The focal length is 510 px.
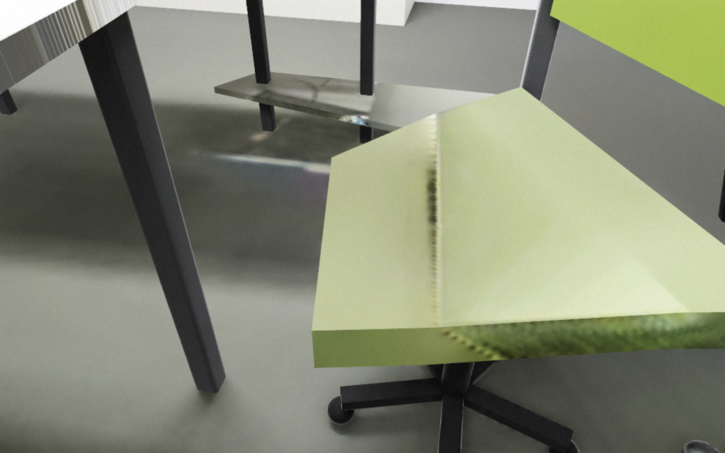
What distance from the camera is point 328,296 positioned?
0.524m

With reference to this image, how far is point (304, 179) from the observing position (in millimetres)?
1506

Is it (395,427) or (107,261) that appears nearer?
(395,427)

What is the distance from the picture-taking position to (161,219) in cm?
68.8

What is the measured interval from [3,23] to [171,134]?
1.410 meters

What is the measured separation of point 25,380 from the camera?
969 mm

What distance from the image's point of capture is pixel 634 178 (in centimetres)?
70.3

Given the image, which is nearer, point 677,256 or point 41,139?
point 677,256

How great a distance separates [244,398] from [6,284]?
2.168ft

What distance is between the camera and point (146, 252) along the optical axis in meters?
1.252

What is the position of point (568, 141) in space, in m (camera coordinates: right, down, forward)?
(0.315, -0.130, 0.778)

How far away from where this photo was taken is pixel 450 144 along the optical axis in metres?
0.766

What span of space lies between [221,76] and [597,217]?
178.6cm

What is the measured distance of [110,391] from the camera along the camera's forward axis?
3.125 ft

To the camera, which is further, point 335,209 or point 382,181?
point 382,181

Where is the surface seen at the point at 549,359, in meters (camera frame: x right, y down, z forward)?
(0.374, 0.267, 1.018)

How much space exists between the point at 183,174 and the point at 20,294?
542 millimetres
